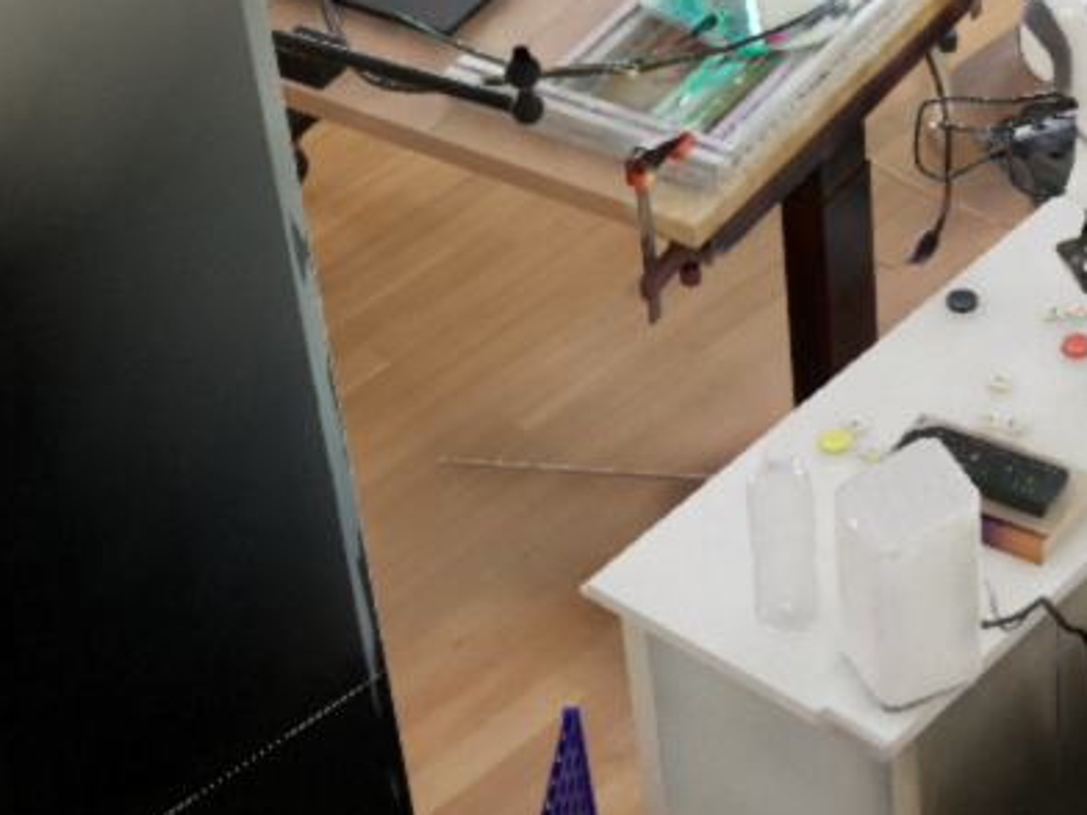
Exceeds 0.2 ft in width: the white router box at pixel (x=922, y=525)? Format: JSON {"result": true}
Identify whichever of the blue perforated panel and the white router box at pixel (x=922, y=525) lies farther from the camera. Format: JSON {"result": "blue perforated panel"}
